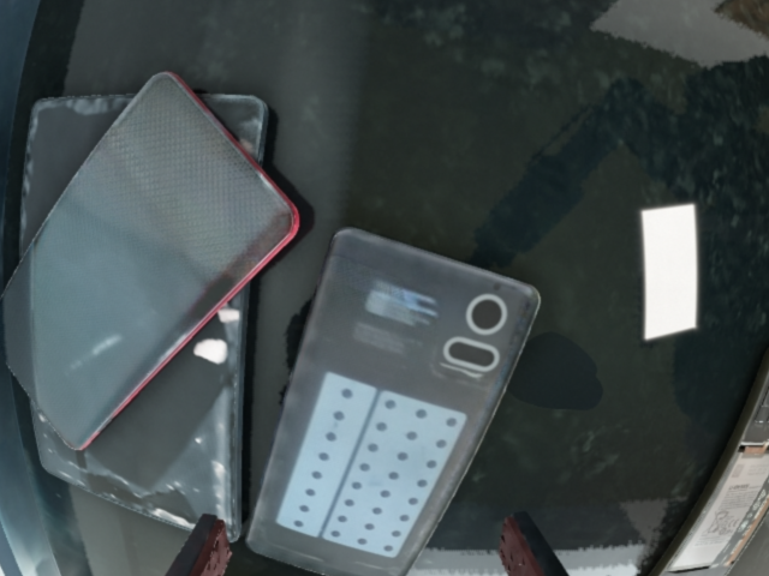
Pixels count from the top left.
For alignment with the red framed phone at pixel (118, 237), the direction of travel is left.
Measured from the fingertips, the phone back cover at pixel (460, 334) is 79 mm away.
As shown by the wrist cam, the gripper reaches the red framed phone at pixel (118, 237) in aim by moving up.
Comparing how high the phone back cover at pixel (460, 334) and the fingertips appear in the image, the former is higher.
